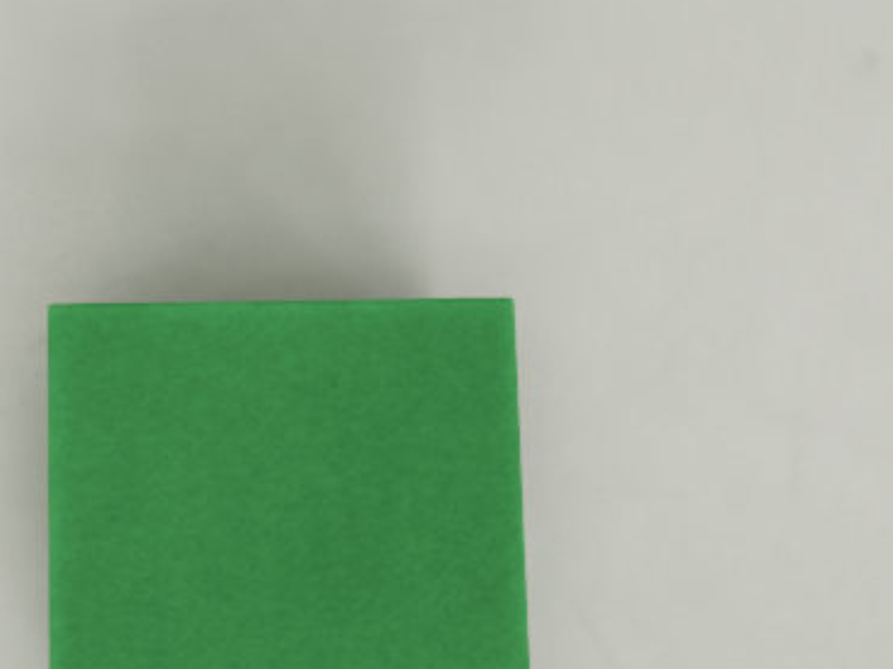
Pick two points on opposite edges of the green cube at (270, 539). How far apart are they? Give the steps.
Real size ≈ 5.0 cm
Edge pixels: (48, 546), (524, 533)
Size in pixels = √((524 − 48)² + (546 − 533)²) = 476 px
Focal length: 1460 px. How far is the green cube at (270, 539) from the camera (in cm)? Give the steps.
Distance from the camera = focal length × real size / size in pixels = 1460 × 5.0 / 476 = 15.3 cm
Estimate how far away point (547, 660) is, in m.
0.20
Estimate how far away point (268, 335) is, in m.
0.15
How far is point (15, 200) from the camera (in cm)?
20.5
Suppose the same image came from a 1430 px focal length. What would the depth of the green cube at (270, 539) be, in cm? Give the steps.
Distance from the camera = focal length × real size / size in pixels = 1430 × 5.0 / 476 = 15.0 cm
